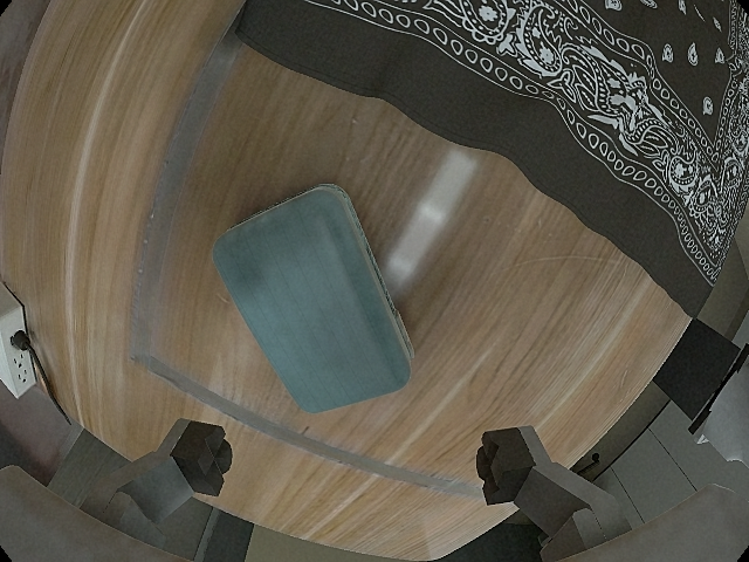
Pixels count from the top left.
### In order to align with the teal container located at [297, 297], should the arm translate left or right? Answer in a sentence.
The teal container located at [297, 297] lies to the gripper's left.

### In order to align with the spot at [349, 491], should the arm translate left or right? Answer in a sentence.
The spot at [349, 491] lies to the gripper's left.

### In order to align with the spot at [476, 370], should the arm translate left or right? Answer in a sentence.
The spot at [476, 370] lies to the gripper's right.

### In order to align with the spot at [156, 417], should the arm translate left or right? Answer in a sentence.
The spot at [156, 417] lies to the gripper's left.

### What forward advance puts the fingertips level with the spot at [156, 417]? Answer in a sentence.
To be level with the spot at [156, 417], the gripper must still advance 12.1 centimeters.

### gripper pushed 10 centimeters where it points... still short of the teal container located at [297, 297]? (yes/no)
no

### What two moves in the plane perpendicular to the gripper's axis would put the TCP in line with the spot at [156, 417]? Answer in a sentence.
Aligning the claw with the spot at [156, 417] in gripper coordinates takes 21.3 centimeters left and 13.7 centimeters down.

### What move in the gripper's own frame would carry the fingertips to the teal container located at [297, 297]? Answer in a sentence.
In the end effector's own frame, reaching the teal container located at [297, 297] takes a move of 2.9 centimeters left, 1.8 centimeters up and 7.1 centimeters forward.

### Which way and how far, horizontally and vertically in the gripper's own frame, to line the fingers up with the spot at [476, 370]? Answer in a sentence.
To line the gripper up with the spot at [476, 370] in its own frame, it should move 8.3 centimeters right and 6.2 centimeters down.

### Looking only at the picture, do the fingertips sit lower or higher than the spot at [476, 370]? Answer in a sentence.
The fingertips are lower in the picture.

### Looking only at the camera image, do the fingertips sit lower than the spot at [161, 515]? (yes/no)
No.

